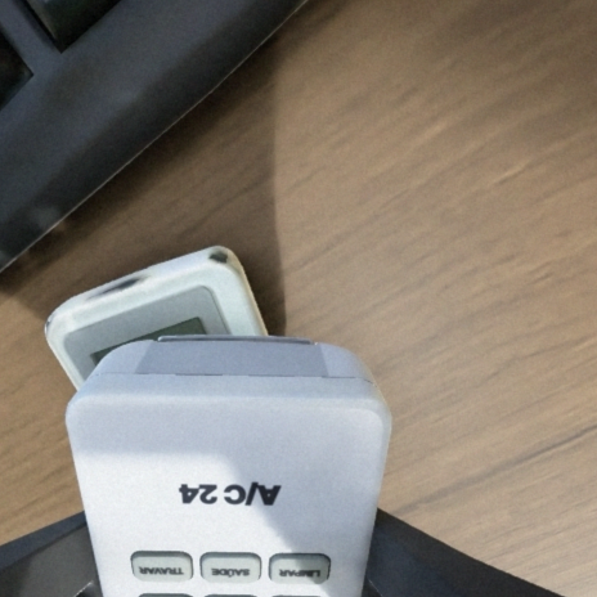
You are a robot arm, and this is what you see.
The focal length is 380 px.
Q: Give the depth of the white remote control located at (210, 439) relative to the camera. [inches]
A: 2.0 in or so.
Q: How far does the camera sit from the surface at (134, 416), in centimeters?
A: Close to 4.7 cm.
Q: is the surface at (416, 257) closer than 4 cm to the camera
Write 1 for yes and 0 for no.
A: 0
